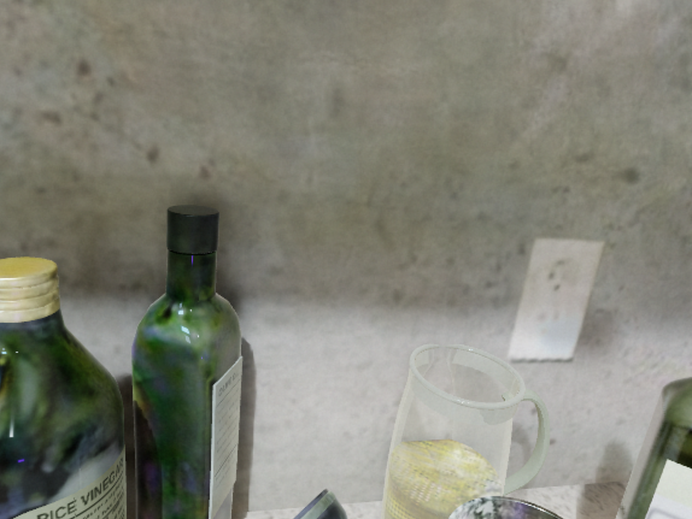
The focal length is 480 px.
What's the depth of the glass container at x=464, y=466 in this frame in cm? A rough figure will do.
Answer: 34 cm.
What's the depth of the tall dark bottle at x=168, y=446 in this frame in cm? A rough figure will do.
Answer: 31 cm.
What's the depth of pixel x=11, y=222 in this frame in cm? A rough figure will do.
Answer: 31 cm.
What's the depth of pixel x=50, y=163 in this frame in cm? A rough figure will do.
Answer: 31 cm.
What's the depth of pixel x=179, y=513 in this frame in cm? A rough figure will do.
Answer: 33 cm.
